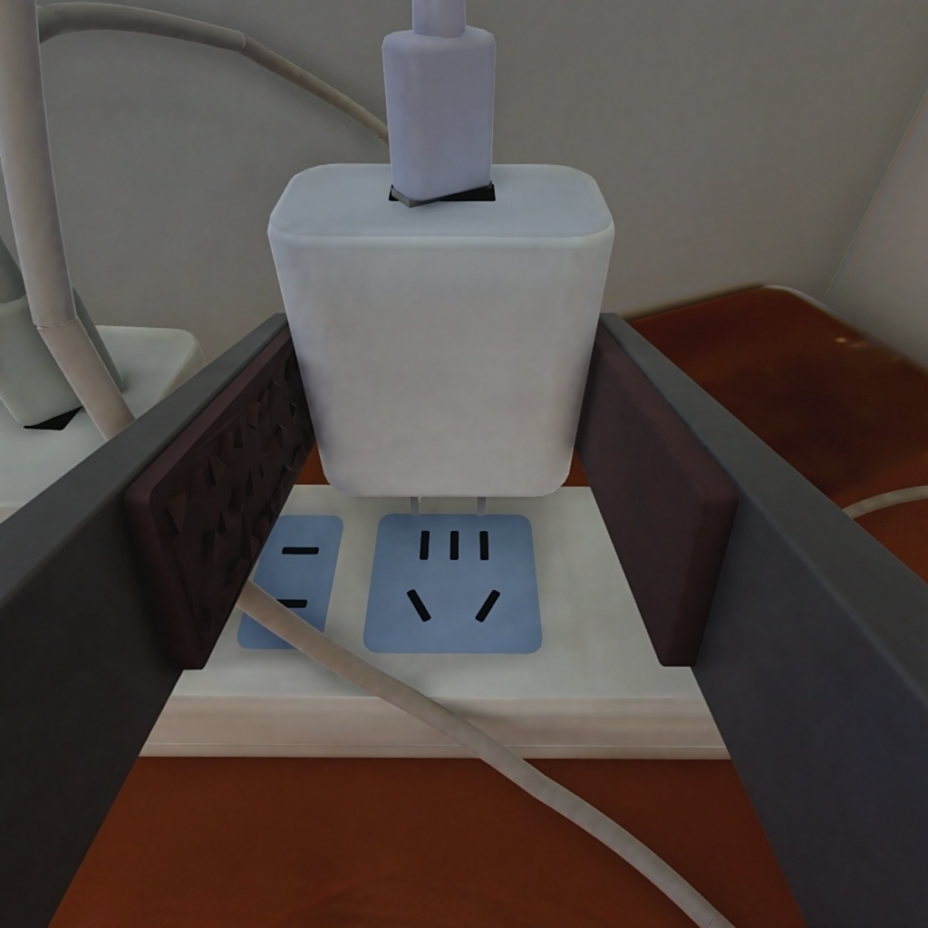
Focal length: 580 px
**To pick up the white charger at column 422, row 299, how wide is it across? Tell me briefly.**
39 mm or so.

